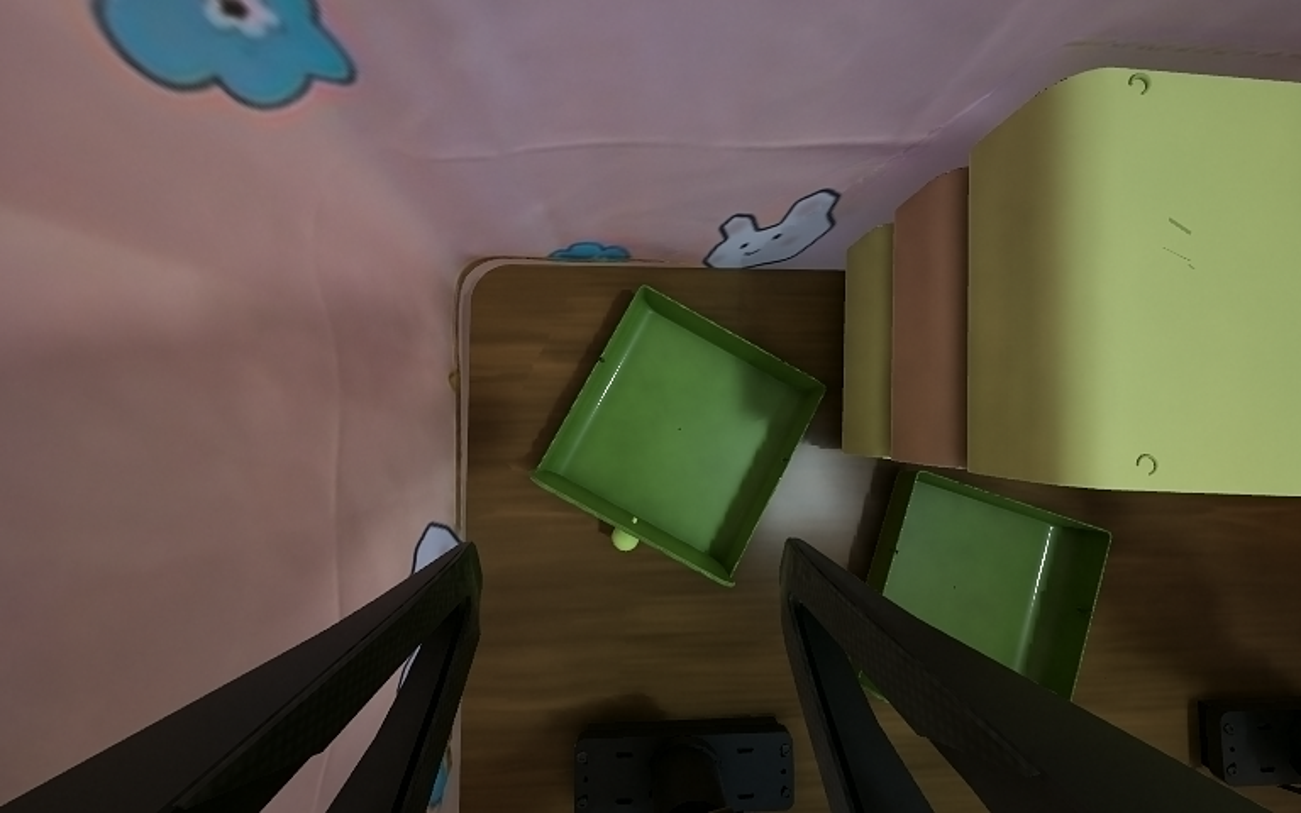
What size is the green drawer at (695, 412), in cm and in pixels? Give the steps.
Physical size ≈ 22.3 cm
Endpoints: (620, 550), (738, 336)
Apparent size = √((738 − 620)² + (550 − 336)²) = 244 px
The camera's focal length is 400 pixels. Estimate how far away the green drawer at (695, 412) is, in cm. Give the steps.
Depth = focal length × physical size / apparent size = 400 × 22.3 / 244 = 36.6 cm
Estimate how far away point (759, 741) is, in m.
0.361
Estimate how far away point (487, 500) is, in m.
0.382
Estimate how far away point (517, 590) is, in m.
0.379
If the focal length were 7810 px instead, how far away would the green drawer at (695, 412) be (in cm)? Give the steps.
Depth = focal length × physical size / apparent size = 7810 × 22.3 / 244 = 713.8 cm
